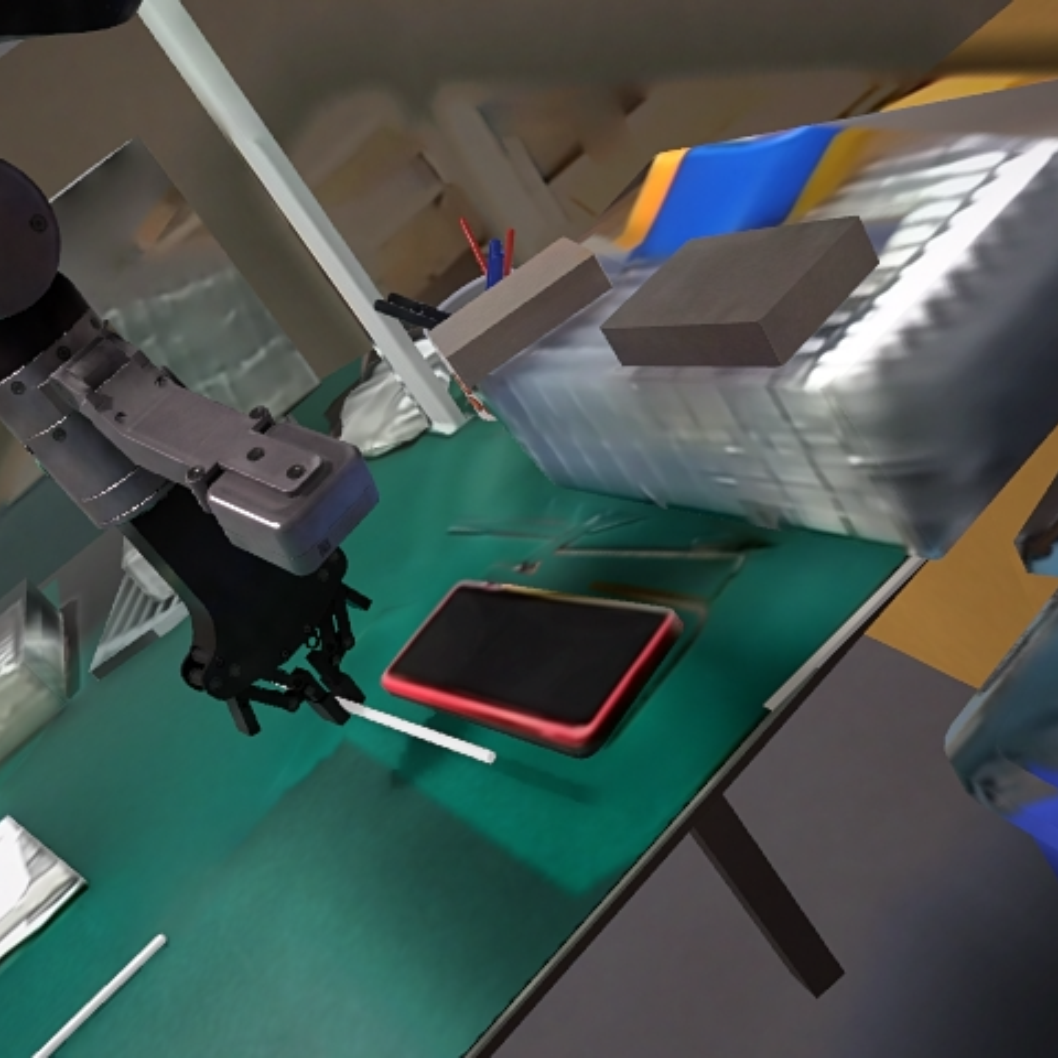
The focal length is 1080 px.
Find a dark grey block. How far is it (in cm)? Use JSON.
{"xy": [713, 316], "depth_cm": 45.2}
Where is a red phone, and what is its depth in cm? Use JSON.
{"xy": [578, 679], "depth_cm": 49.0}
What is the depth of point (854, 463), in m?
0.424
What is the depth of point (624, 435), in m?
0.546
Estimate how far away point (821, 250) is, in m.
0.441
